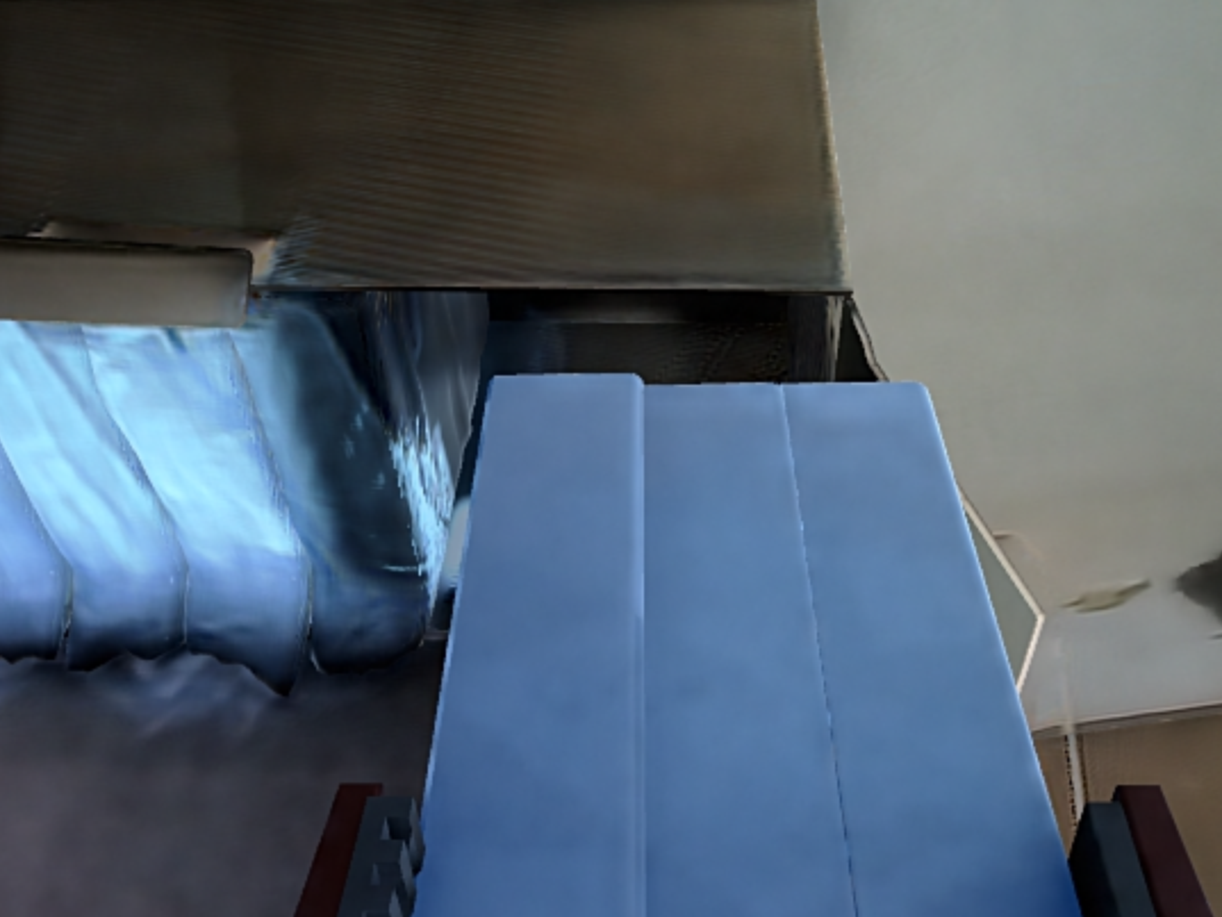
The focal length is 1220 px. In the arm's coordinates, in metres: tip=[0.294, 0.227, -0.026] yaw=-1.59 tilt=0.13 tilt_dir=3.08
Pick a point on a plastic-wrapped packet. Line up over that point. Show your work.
Plastic-wrapped packet: at (342, 419)
Going straight down, the gripper lands at: (747, 808)
Offset right in the image ≈ -0.066 m
Offset up in the image ≈ -0.039 m (measured in the arm's xy plane; from this camera angle, the point appears above the landing spot)
Image right, in the arm's axes = (cos(yaw), sin(yaw)) = (cos(-1.59), sin(-1.59)) = (-0.019, -1.000)
Image up, in the arm's axes = (-sin(yaw), cos(yaw)) = (1.000, -0.019)
Move = offset right * image right + offset up * image up = -0.066 * (-0.019, -1.000) + (-0.039) * (1.000, -0.019) = (-0.038, 0.067) m
Target = tip + move = (0.294, 0.227) + (-0.038, 0.067) = (0.256, 0.294) m
Length of the move = sqrt((-0.038)^2 + 0.067^2) = 0.077 m
Lined up before the move (within 0.02 m)? 0.077 >= 0.02, so no
